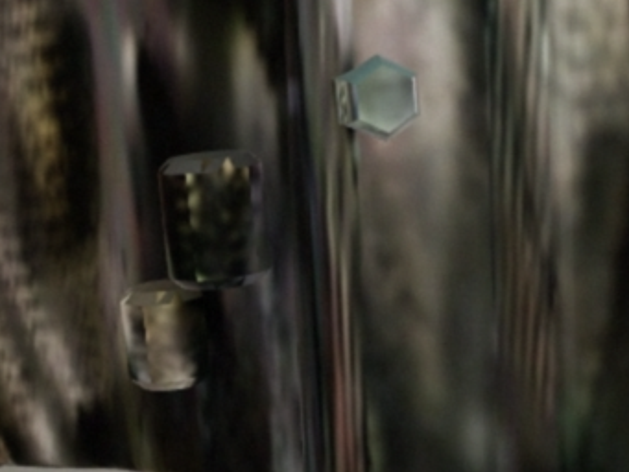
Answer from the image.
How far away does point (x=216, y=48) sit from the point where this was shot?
Roughly 9.3in

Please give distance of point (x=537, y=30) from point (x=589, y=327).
Roughly 1.7in

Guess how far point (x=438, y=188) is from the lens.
Roughly 8.0in

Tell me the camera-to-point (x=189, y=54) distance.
Roughly 9.5in

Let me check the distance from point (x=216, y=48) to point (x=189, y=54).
Roughly 0.3in

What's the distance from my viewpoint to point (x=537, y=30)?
Roughly 7.5in

